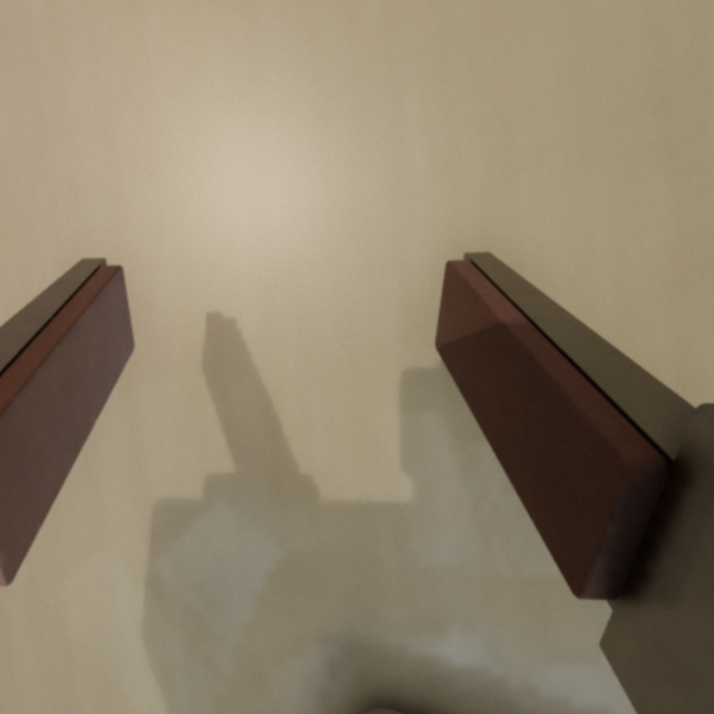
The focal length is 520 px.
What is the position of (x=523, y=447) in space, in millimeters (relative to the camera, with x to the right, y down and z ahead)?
(15, 9, 59)

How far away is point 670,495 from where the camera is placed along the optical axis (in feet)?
0.143

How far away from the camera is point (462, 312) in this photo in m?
0.076

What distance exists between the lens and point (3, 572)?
42mm

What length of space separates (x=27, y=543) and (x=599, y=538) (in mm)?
50

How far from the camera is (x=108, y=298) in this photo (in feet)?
0.224

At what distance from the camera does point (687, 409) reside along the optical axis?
49 millimetres

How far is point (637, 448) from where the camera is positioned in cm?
4.5

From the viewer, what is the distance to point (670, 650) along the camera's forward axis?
4.4cm

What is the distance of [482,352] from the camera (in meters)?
0.069

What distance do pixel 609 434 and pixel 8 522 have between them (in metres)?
0.051

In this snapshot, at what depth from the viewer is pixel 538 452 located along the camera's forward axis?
0.184 feet

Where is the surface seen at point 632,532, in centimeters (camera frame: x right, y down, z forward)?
(2.0, 1.3, 4.6)

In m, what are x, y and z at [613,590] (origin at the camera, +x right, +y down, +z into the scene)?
(0.020, 0.019, 0.050)
